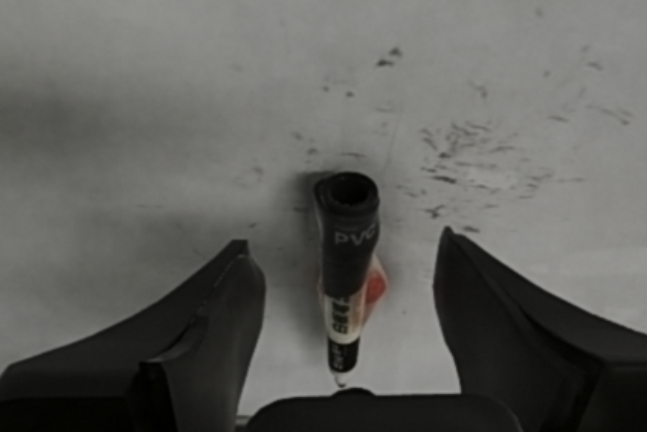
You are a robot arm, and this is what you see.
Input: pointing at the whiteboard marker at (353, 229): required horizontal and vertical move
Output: 0.1 cm to the right and 0.8 cm up
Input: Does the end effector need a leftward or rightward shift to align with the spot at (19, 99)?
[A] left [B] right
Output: [A]
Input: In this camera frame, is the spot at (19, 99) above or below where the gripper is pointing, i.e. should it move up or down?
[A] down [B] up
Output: [B]
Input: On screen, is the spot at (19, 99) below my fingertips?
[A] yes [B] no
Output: [B]
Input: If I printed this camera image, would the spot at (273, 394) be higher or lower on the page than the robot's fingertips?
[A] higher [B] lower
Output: [B]
